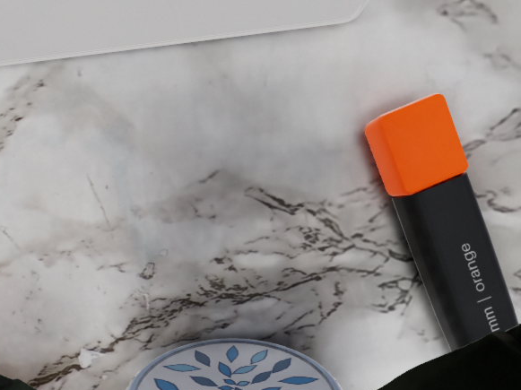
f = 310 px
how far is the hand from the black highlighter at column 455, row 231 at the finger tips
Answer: 9.4 centimeters
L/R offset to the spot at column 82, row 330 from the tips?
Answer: left: 5.3 centimeters
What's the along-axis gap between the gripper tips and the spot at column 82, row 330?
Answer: 3.9 centimeters
